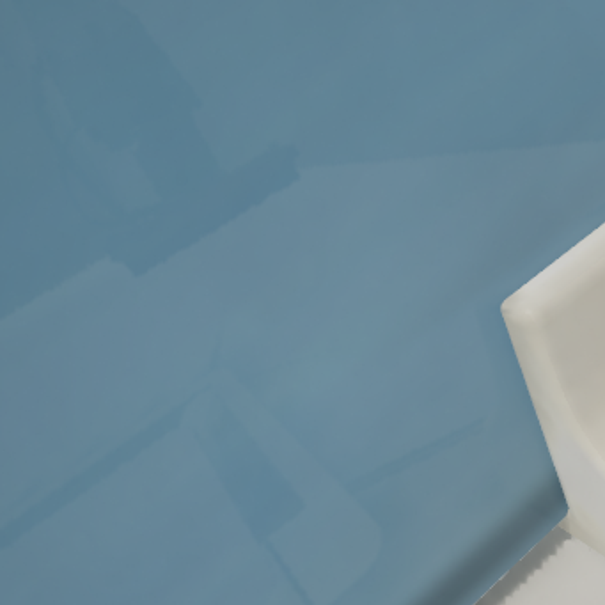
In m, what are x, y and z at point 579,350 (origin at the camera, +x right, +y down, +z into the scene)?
(0.038, 0.007, 0.068)

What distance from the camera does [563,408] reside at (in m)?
0.069

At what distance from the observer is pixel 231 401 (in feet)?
0.189

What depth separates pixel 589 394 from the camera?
0.229 ft

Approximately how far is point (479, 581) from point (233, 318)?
0.201 feet

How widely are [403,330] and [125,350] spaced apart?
1.27 inches

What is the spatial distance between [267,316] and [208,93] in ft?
0.072

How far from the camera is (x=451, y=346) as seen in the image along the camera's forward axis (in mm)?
68

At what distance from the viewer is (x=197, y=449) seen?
0.057 meters

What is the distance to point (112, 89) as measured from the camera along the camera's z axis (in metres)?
0.048

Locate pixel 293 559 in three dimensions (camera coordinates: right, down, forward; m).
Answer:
(-0.001, 0.033, 0.064)

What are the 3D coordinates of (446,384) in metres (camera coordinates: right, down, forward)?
(0.020, 0.011, 0.069)

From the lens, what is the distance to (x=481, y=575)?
8.0 cm

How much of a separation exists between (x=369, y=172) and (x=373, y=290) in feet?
0.043

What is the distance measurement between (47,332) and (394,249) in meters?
0.037

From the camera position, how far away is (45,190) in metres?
0.048

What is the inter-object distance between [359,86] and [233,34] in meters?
0.014

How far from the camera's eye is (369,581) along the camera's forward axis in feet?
0.231
